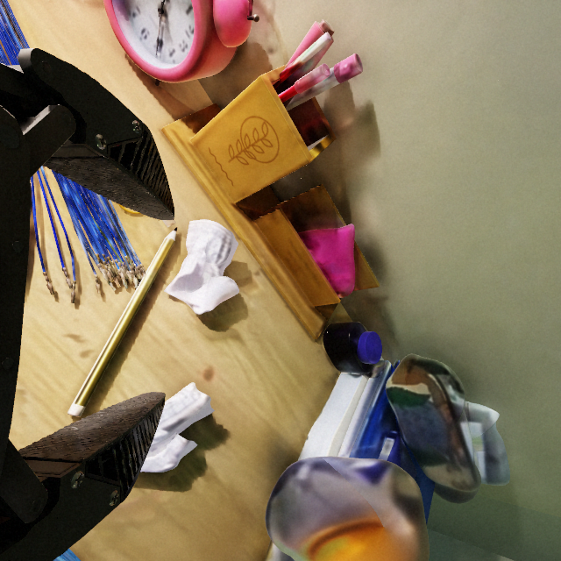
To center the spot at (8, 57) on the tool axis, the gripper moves 5.2 inches to the left and 6.8 inches up.
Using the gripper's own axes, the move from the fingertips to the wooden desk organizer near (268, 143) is 1.6 inches to the right, 5.4 inches up and 2.9 inches forward.
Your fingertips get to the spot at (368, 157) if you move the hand 5.1 inches to the right, 5.5 inches up and 4.4 inches forward.
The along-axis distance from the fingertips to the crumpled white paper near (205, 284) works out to 4.0 inches.
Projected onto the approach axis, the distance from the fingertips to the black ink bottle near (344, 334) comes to 8.4 inches.
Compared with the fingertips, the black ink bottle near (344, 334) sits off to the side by 4.3 inches to the right.
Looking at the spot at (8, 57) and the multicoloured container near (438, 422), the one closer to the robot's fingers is the spot at (8, 57).
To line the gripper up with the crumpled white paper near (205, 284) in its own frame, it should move 0.9 inches to the left and 0.7 inches up.
